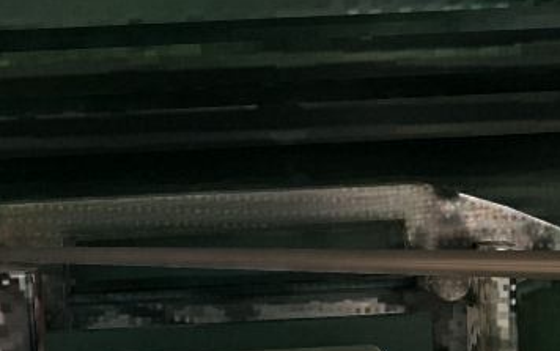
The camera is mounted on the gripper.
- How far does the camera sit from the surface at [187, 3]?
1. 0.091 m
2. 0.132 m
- 1
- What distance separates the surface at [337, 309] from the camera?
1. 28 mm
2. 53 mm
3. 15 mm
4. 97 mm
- 4
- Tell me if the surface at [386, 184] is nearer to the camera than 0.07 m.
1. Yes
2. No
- 2
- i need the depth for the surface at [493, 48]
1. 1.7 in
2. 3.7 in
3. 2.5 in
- 2
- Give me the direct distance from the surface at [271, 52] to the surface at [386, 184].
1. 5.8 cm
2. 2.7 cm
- 2
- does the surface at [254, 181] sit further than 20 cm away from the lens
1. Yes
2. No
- 2
